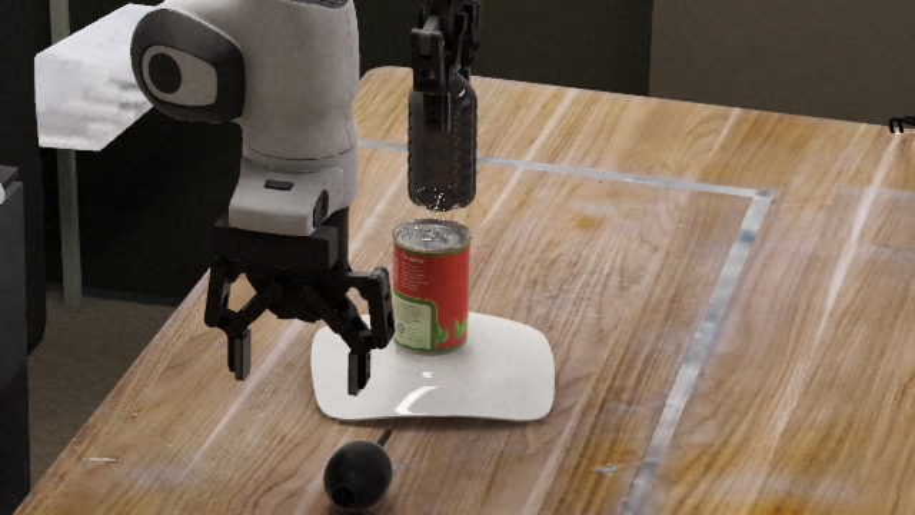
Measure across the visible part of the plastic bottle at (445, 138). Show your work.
True span ≈ 5.7 cm
Opposite edges: (408, 138), (476, 138)
Apparent span = 476 − 408 = 68 px
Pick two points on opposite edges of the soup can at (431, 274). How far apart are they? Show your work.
True span ≈ 12.0 cm
Opposite edges: (431, 219), (431, 356)
Apparent span = 356 − 219 = 137 px
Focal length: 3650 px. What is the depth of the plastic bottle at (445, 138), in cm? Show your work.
Depth = focal length × true span / apparent span = 3650 × 5.7 / 68 = 306.0 cm
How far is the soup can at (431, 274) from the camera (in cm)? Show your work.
Depth = focal length × true span / apparent span = 3650 × 12.0 / 137 = 319.7 cm
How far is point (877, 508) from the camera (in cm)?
297.4
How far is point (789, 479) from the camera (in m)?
3.02
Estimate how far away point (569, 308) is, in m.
3.31
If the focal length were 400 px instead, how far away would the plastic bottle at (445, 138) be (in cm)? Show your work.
Depth = focal length × true span / apparent span = 400 × 5.7 / 68 = 33.5 cm
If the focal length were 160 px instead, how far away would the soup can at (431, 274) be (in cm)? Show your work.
Depth = focal length × true span / apparent span = 160 × 12.0 / 137 = 14.0 cm
